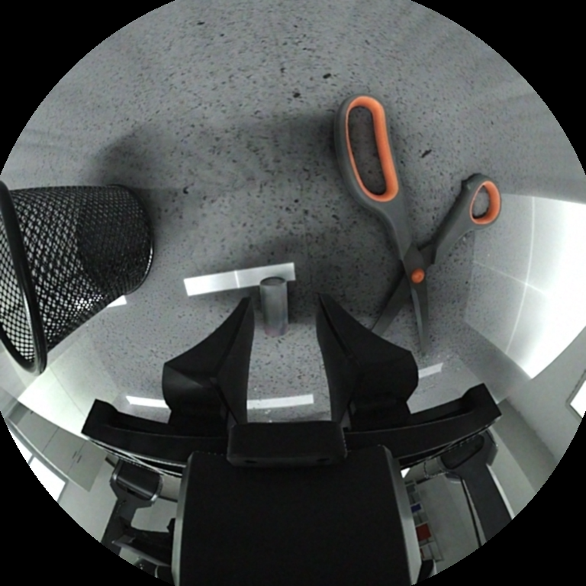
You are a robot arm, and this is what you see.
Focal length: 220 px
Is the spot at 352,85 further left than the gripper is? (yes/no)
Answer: No
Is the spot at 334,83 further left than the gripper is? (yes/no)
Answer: No
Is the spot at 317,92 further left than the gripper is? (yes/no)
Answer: No
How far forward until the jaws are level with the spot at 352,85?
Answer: 4.0 centimetres
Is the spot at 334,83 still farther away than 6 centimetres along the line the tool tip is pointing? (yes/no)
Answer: No
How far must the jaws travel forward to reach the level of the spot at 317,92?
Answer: 3.8 centimetres
